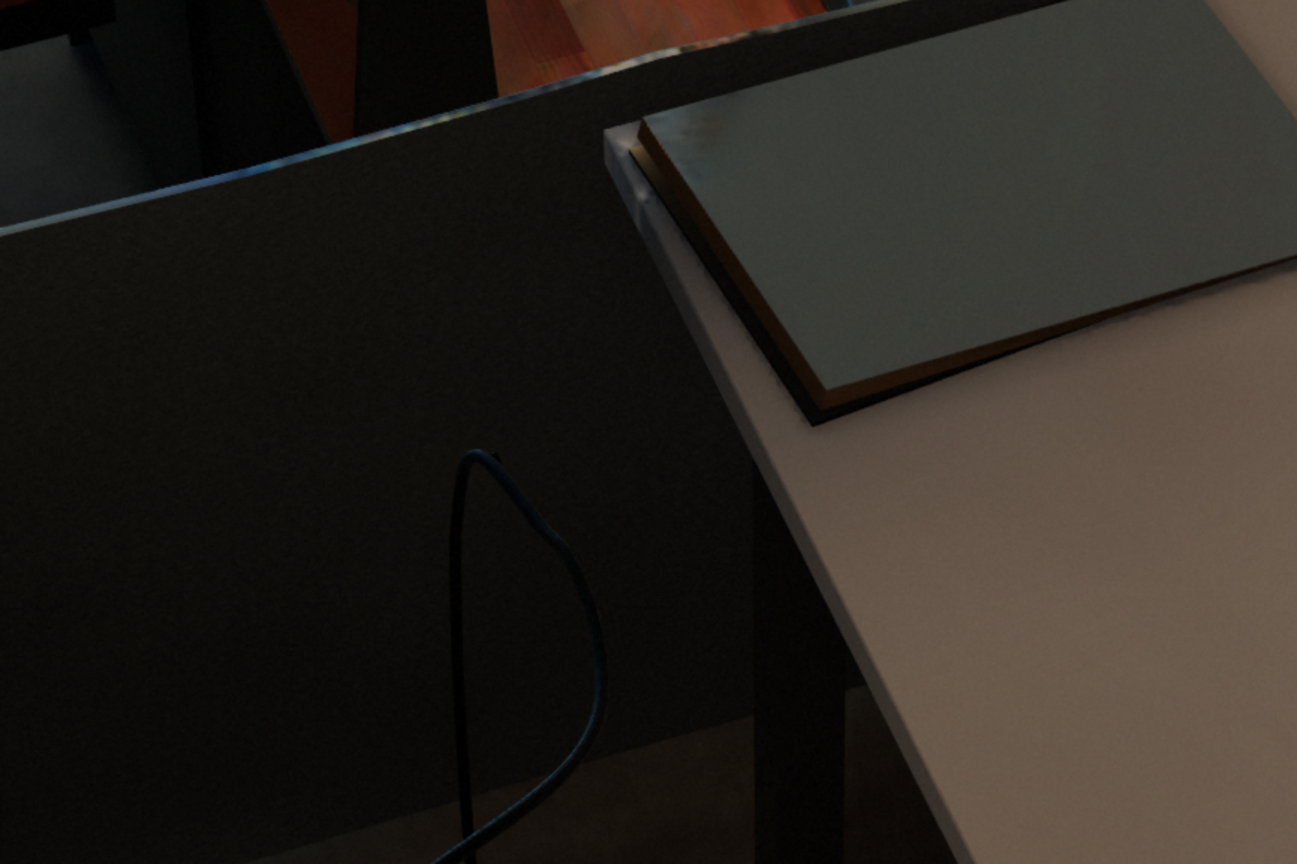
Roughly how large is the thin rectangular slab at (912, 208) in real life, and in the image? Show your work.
Physical size ≈ 31.1 cm
Edge pixels: (712, 277), (1270, 85)
Apparent size = √((1270 - 712)² + (277 - 85)²) = 590 px
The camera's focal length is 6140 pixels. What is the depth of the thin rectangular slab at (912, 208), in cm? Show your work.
Depth = focal length · physical size / apparent size = 6140 · 31.1 / 590 = 323.7 cm
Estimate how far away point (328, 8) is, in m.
3.430
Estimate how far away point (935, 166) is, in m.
3.107
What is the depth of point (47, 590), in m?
3.376
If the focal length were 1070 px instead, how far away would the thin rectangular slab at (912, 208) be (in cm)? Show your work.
Depth = focal length · physical size / apparent size = 1070 · 31.1 / 590 = 56.4 cm
